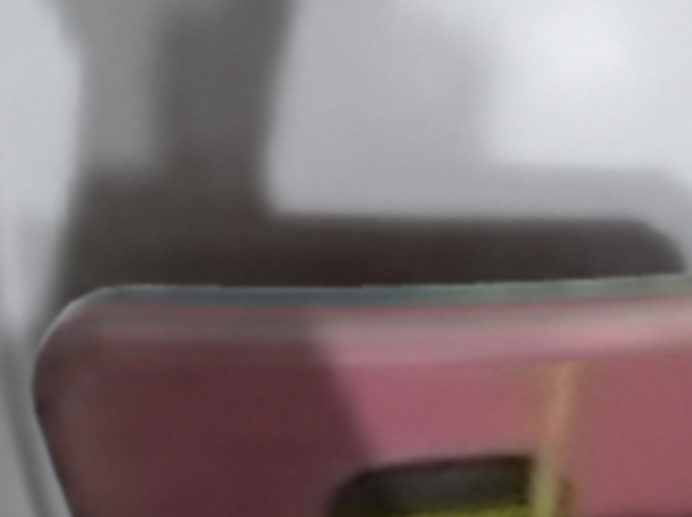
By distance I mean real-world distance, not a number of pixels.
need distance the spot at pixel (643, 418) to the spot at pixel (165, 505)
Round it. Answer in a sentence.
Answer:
It's about 5 centimetres.
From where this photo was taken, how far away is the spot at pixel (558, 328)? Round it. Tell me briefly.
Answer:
Roughly 6 centimetres from the viewpoint.
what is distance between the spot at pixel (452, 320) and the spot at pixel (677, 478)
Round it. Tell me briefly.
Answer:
Best guess: 3 centimetres.
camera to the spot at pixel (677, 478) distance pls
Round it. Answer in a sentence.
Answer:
That's 7 centimetres.
